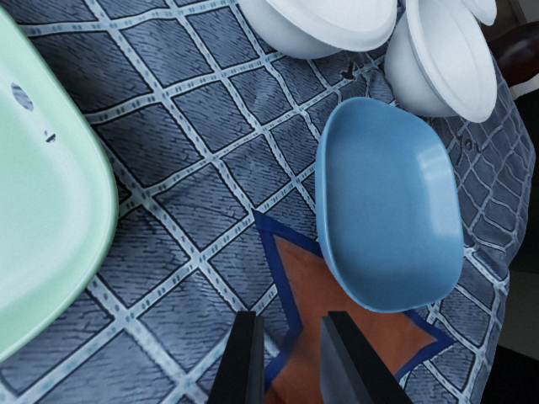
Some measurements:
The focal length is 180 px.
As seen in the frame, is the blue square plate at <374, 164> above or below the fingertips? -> Above.
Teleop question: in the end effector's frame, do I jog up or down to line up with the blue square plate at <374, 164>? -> Up.
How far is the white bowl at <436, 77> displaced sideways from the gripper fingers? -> Right by 11.6cm.
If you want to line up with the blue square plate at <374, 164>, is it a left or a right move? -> Right.
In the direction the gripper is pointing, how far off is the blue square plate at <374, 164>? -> Approx. 9.7cm.
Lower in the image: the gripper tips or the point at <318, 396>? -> The point at <318, 396>.
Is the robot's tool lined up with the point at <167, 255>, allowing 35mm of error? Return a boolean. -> False
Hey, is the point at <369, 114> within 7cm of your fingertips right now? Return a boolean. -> False
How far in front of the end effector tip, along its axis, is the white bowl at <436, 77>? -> Approx. 7.4cm.
